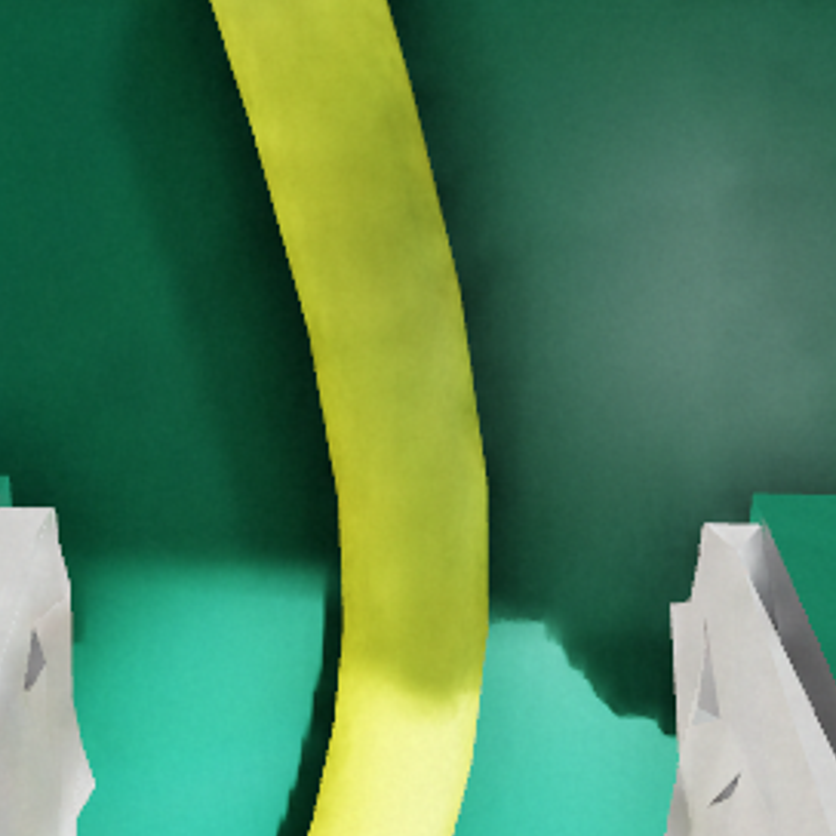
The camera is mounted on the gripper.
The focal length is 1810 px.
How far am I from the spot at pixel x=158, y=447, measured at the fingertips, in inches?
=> 0.5 in
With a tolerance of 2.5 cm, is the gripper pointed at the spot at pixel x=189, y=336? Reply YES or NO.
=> YES
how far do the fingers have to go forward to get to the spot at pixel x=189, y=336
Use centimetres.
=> 0.8 cm
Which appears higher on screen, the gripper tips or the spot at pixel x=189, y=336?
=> the spot at pixel x=189, y=336
